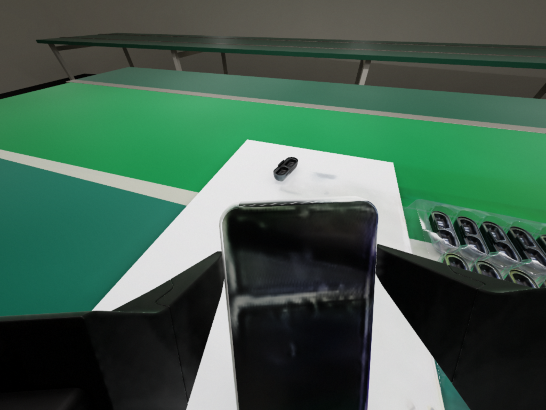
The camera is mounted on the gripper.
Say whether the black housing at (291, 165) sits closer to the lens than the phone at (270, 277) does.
no
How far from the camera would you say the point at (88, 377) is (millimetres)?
The camera sees the point at (88, 377) at a depth of 35 millimeters.
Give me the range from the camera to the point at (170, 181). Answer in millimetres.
The distance between the camera and the point at (170, 181) comes out to 372 millimeters.
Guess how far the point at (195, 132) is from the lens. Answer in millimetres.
The camera sees the point at (195, 132) at a depth of 521 millimeters.
